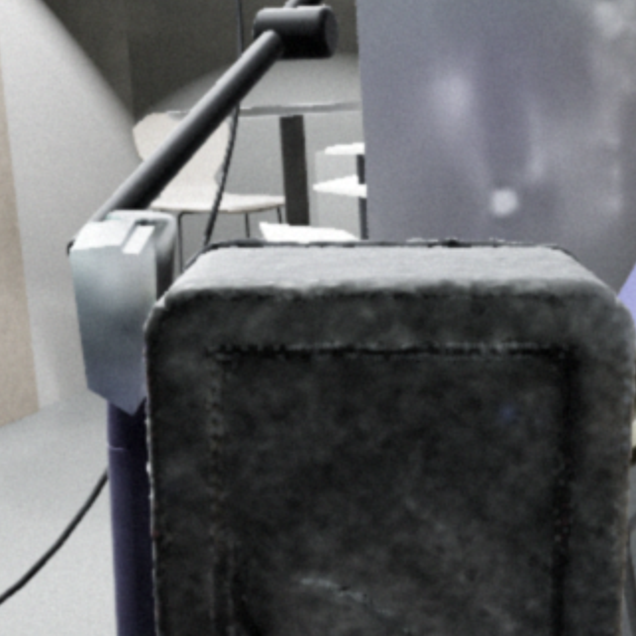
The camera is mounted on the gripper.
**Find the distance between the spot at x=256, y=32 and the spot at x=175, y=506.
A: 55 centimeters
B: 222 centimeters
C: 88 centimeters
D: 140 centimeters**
A

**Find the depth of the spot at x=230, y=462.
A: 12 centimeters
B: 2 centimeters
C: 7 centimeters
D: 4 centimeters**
A

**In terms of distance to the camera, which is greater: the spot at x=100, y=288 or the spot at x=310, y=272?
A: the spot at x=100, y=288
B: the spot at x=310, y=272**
A

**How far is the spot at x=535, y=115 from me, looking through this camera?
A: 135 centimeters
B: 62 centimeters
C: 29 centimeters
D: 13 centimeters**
A

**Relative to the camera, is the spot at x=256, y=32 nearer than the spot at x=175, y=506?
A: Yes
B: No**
B

